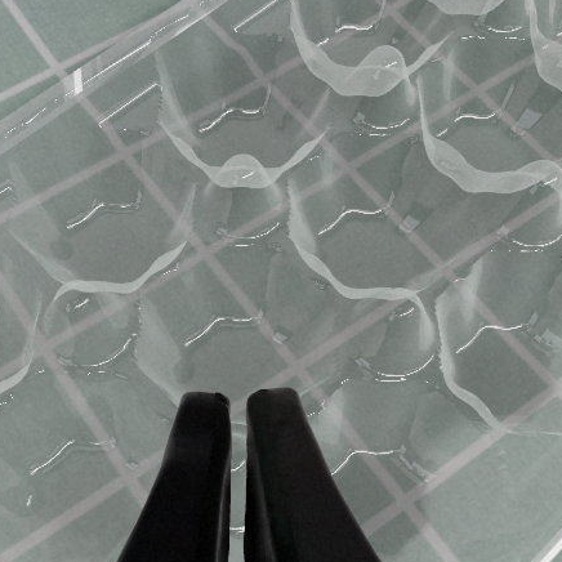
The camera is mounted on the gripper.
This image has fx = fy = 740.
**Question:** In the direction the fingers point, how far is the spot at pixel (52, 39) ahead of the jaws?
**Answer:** It's 15.8 cm.

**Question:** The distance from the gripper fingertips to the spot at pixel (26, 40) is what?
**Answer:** About 16.8 cm.

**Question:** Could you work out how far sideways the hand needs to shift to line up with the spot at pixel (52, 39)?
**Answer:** Roughly 5.1 cm to the left.

